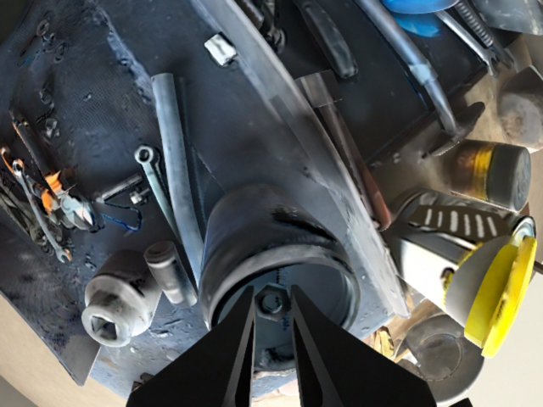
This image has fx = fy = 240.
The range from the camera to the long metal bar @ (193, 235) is 0.183 meters.
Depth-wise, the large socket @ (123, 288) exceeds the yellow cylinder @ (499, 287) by 0.067 meters.
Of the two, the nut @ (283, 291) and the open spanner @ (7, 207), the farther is the open spanner.
